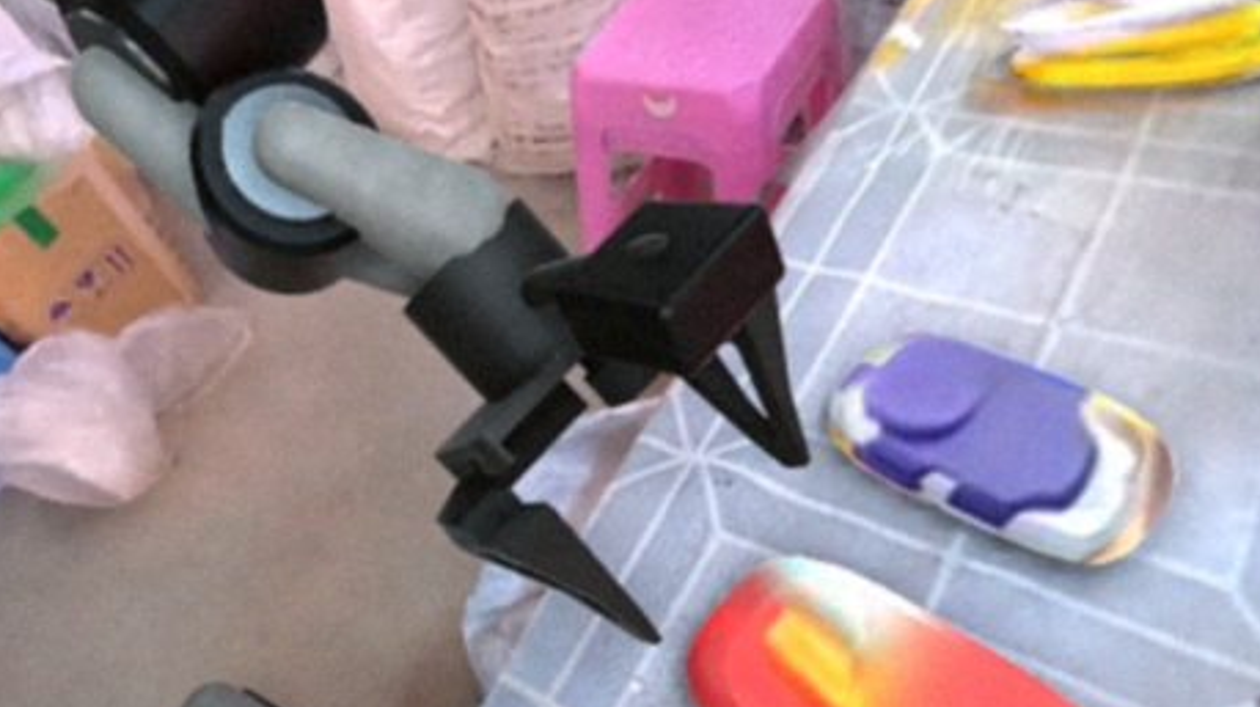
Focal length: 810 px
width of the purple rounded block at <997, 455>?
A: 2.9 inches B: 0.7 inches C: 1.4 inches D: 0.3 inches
A
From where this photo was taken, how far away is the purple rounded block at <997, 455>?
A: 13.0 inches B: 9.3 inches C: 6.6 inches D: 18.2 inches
A
